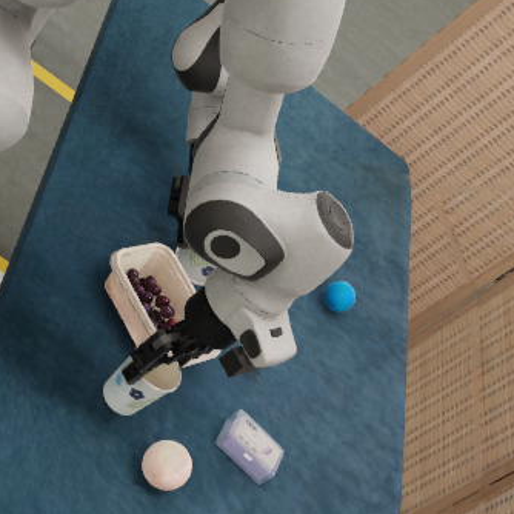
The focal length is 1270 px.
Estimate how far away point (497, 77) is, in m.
2.47
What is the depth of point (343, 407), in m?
1.94
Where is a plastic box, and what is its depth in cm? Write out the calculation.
Pixel: (262, 462)
Opposite edges: (224, 422), (275, 471)
Size in pixels = sqrt((275 - 224)**2 + (471 - 422)**2) = 71 px
True size ~ 9.4 cm
Distance from the camera = focal length * true size / size in pixels = 1270 * 9.4 / 71 = 168.1 cm
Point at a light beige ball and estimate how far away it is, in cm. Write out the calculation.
Pixel: (165, 471)
Opposite edges: (149, 447), (184, 482)
Size in pixels = sqrt((184 - 149)**2 + (482 - 447)**2) = 49 px
True size ~ 6.1 cm
Distance from the camera = focal length * true size / size in pixels = 1270 * 6.1 / 49 = 158.1 cm
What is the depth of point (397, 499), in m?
1.91
